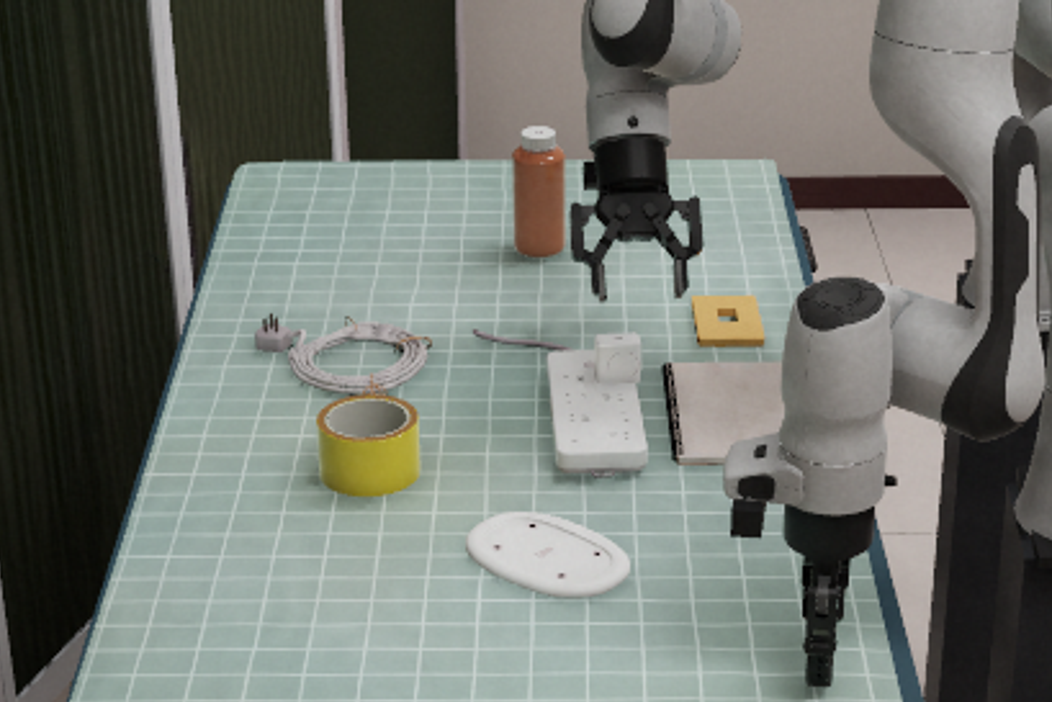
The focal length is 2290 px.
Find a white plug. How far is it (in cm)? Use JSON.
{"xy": [621, 361], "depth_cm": 235.7}
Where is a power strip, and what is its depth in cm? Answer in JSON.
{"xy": [608, 446], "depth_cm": 224.9}
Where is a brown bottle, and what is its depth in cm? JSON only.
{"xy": [538, 171], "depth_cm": 266.7}
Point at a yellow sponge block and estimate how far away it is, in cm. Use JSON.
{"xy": [742, 330], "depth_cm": 251.9}
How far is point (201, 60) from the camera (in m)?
3.31
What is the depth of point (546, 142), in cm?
266.5
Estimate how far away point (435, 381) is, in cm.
243.6
